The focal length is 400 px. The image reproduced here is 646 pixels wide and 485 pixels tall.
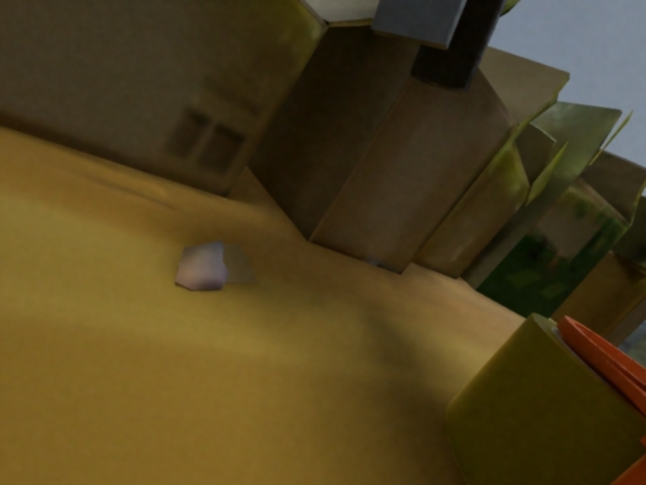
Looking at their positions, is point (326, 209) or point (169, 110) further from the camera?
point (326, 209)

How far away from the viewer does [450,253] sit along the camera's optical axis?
16.39 inches

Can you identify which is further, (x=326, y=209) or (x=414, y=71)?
(x=326, y=209)

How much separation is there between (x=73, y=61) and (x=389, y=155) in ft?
0.525

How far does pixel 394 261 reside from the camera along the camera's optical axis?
0.299 meters

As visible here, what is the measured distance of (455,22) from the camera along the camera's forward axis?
117mm

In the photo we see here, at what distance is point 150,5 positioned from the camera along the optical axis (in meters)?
0.148

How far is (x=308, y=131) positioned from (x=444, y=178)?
0.098 meters

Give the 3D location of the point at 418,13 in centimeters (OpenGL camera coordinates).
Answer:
(2.9, 6.9, -12.0)

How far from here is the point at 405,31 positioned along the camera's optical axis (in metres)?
0.123

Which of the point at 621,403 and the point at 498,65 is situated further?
the point at 498,65

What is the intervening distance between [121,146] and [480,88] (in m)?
0.204

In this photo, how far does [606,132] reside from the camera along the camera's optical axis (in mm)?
418

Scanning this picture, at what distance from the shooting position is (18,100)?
14.0cm

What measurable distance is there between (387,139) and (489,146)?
9.3 centimetres

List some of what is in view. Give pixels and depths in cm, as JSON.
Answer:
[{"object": "small pinkish scrap", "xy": [225, 263], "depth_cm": 14.1}]

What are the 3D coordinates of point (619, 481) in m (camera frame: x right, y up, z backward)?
(0.050, -0.040, -0.067)

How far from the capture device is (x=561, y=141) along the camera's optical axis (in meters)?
0.459
